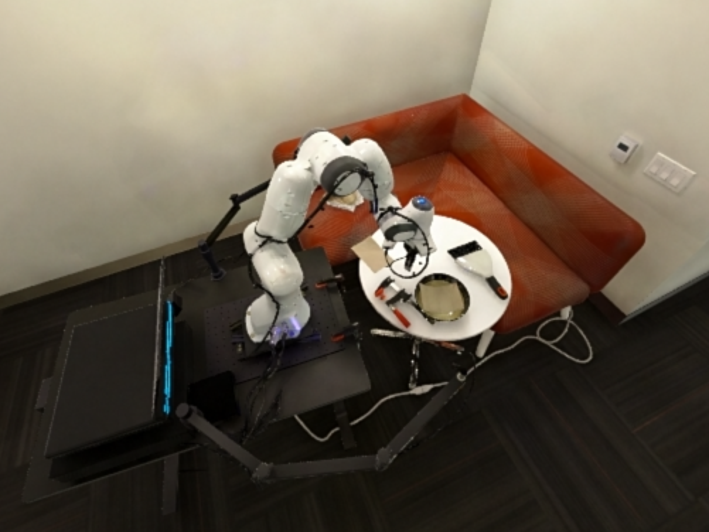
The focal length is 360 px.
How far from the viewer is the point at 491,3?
200.4cm

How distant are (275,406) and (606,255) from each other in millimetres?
1528

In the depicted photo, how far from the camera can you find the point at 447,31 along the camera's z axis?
2.036 meters

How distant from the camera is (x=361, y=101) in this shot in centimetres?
216.4

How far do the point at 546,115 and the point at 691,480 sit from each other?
1797 mm

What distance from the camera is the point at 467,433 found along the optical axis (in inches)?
74.30

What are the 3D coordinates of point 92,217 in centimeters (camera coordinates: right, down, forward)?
(-157.3, -30.3, 201.9)

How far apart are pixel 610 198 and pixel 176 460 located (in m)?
2.458

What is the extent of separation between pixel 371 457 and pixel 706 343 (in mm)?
2304

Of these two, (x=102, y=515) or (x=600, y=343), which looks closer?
(x=102, y=515)

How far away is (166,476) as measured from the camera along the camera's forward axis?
1717mm

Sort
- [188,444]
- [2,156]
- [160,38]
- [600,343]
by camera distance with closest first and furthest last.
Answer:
[188,444]
[160,38]
[2,156]
[600,343]

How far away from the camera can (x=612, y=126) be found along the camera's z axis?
1721 millimetres

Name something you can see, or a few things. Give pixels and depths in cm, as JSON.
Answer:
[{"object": "bowl", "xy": [464, 295], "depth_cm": 141.1}, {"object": "laptop", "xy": [111, 388], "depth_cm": 102.6}, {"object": "brush", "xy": [467, 258], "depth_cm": 152.4}]

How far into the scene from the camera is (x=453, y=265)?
5.064 feet

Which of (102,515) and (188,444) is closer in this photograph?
(188,444)

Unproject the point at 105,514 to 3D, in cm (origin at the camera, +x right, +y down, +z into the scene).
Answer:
(-110.6, 106.4, 168.6)

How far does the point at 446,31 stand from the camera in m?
2.032
